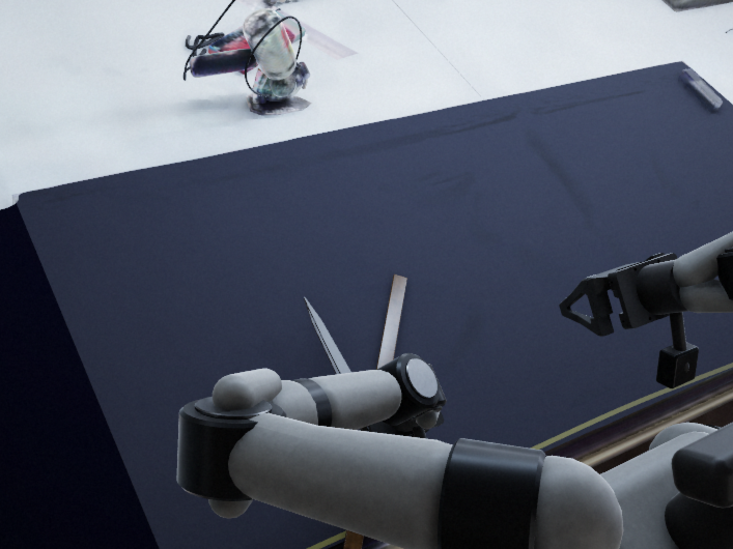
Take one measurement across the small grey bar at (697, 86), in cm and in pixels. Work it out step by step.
Physical size: about 12.6 cm
Endpoints: (682, 70), (718, 108)
Size in pixels = sqrt((718 - 682)^2 + (108 - 70)^2) = 52 px
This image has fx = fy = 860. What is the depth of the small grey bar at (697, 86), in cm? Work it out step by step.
Distance = focal length * physical size / size in pixels = 860 * 12.6 / 52 = 208.4 cm
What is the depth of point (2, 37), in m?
1.70
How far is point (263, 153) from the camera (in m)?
1.57
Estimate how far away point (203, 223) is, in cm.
143.2
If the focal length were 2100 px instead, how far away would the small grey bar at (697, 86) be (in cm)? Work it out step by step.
Distance = focal length * physical size / size in pixels = 2100 * 12.6 / 52 = 508.8 cm
